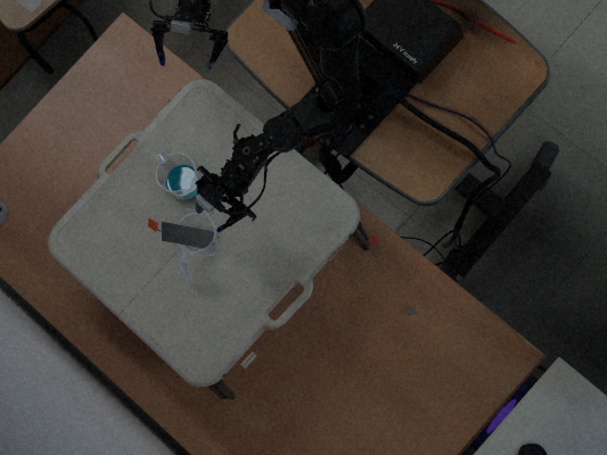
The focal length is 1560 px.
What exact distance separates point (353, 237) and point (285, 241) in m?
0.26

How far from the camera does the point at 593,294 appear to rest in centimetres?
425.3

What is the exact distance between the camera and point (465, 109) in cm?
368.4

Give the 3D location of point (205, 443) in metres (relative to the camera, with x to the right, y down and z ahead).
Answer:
(-0.225, 0.497, 3.583)

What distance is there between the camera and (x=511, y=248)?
4340mm

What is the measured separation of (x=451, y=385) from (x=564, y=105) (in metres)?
1.24

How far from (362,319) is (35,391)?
1.15 meters

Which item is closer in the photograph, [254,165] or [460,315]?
[254,165]

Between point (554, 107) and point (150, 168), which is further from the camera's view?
point (554, 107)

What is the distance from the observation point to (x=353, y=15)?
3016mm

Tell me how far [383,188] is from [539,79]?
2.953 ft

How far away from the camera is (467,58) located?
12.213 feet

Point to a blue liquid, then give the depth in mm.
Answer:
[183, 172], 3527 mm

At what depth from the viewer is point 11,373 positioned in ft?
8.44

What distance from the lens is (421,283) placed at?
3589 mm

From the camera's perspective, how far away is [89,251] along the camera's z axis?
354.6 cm

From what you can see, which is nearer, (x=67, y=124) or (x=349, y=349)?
(x=349, y=349)

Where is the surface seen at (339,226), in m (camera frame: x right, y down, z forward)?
(0.081, -0.001, 3.437)

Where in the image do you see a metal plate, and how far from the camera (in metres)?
(190, 237), 3.438 metres
